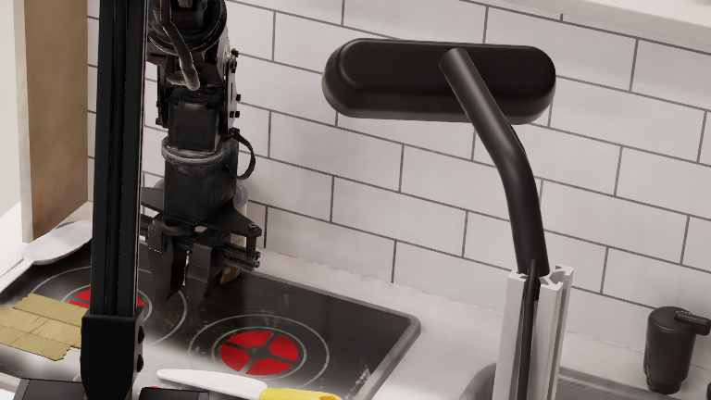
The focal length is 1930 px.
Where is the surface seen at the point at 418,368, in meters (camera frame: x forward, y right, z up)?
(1.248, 0.041, -0.109)

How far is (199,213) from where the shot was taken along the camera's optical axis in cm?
119.4

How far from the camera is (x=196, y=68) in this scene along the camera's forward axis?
112.4 centimetres

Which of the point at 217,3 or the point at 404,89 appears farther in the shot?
the point at 217,3

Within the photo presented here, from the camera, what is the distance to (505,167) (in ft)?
2.338

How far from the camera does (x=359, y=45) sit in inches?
29.64

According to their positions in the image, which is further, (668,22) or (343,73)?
(668,22)

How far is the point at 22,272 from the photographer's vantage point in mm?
1289

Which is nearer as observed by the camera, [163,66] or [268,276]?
[163,66]

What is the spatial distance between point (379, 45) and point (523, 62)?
5.8cm

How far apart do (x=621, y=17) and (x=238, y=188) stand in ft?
1.174

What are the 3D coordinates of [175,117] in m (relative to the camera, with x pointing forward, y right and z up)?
(1.167, -0.109, 0.050)

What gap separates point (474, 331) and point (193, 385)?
20.3cm

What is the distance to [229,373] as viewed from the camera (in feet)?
4.006

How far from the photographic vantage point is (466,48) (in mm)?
760

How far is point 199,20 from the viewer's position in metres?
1.062

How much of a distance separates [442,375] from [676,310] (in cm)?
15.5
